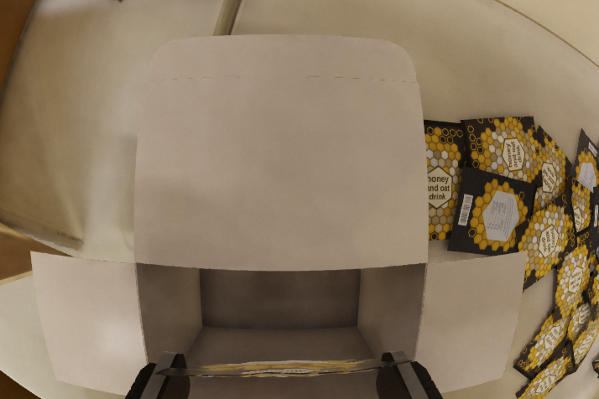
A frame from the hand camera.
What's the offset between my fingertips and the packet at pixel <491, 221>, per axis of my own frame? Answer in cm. 19.1 centimetres right; 1.0 centimetres up; 13.2 centimetres forward
